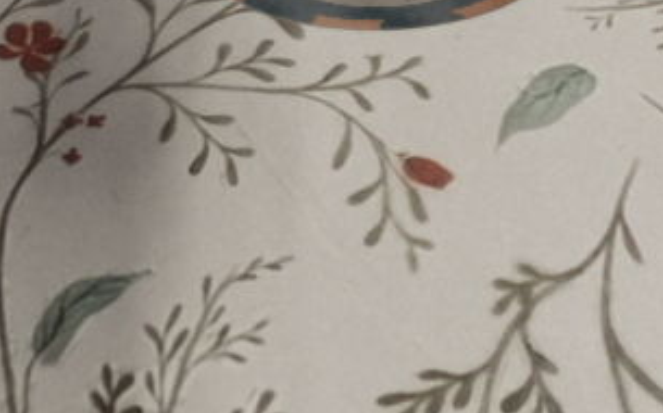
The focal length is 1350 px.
Input: Estimate depth: the surface at x=103, y=240. Measure in cm.
Output: 26.4 cm.
Input: Estimate depth: the surface at x=442, y=11. Measure in cm.
Output: 16.3 cm.
Input: Estimate depth: the surface at x=448, y=257. Measure in cm.
Output: 26.4 cm.
Input: Estimate depth: the surface at x=159, y=359. Measure in cm.
Output: 24.7 cm.
Input: Estimate depth: the surface at x=35, y=85. Measure in cm.
Output: 28.9 cm.
